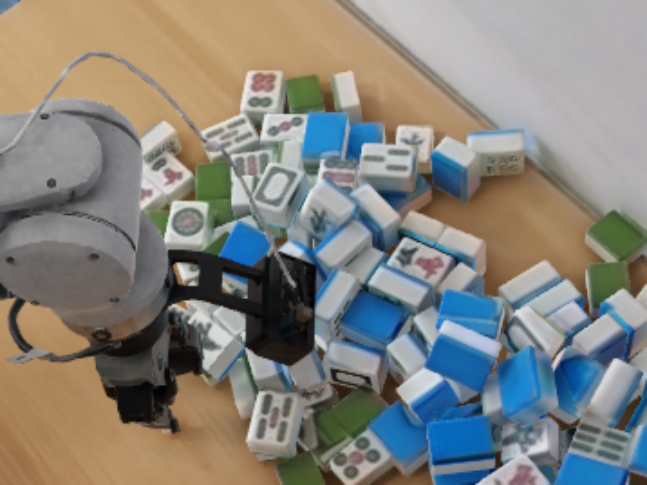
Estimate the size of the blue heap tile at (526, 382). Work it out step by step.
Physical size ~ 4.9 cm
Endpoints: (522, 349), (532, 421)
Size in the image = sqrt((532 - 522)**2 + (421 - 349)**2) = 73 px
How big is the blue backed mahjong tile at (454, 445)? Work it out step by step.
Physical size ~ 4.3 cm
Endpoints: (430, 449), (493, 441)
Size in the image = sqrt((493 - 430)**2 + (449 - 441)**2) = 64 px
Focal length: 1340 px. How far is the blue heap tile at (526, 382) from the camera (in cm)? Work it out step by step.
Distance from the camera = focal length * physical size / size in the image = 1340 * 4.9 / 73 = 89.9 cm
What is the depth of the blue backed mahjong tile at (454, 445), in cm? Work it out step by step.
Distance from the camera = focal length * physical size / size in the image = 1340 * 4.3 / 64 = 90.0 cm
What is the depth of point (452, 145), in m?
1.03
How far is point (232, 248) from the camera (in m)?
0.99
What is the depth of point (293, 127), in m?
1.08
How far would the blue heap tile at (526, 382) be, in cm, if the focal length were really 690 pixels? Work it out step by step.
Distance from the camera = focal length * physical size / size in the image = 690 * 4.9 / 73 = 46.3 cm
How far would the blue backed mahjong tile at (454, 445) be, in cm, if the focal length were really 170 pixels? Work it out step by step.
Distance from the camera = focal length * physical size / size in the image = 170 * 4.3 / 64 = 11.4 cm
